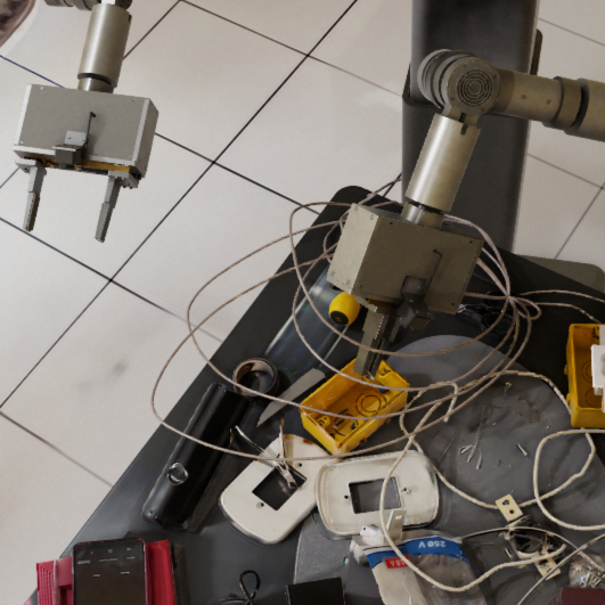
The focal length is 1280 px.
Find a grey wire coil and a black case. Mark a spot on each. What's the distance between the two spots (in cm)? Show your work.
Grey wire coil: at (516, 313), depth ≈ 140.1 cm
Black case: at (191, 475), depth ≈ 133.4 cm
Offset in the image plane ≈ 39.3 cm
Depth offset = 140.1 − 133.4 = 6.7 cm
Distance = √(offset in the image plane² + depth offset²) = √(39.3² + 6.7²) = 39.9 cm
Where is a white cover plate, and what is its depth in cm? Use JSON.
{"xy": [276, 525], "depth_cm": 131.3}
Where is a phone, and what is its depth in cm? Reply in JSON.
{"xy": [121, 586], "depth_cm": 126.7}
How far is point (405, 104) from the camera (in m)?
1.603
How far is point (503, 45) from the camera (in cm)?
148.7
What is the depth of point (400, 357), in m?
1.414
